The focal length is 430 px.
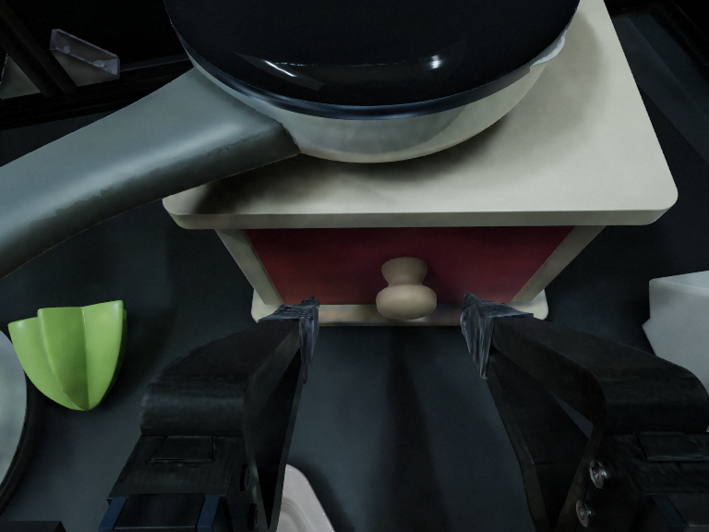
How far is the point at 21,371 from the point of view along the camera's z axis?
202 millimetres

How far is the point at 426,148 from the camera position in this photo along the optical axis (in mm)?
110

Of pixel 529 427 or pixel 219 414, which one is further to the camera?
pixel 529 427

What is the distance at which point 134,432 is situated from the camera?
0.662 feet

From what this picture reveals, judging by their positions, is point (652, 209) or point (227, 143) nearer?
point (227, 143)

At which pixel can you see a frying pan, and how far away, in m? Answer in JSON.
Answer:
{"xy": [215, 137], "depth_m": 0.099}

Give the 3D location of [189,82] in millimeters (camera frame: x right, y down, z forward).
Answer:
(-42, -47, 109)

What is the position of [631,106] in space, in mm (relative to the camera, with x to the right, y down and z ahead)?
(89, -51, 136)

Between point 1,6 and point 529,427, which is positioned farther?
point 1,6

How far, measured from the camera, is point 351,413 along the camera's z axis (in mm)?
203

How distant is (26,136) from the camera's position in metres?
0.286

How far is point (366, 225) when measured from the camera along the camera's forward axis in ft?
0.422

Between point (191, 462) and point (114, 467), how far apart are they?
15.7 cm

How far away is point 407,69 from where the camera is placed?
0.091 meters

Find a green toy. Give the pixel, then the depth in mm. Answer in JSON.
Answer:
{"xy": [57, 349], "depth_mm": 182}

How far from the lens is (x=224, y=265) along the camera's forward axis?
0.784 ft

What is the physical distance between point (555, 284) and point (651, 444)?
0.163m

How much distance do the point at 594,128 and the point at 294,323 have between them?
110mm

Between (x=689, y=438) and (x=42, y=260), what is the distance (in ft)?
0.963
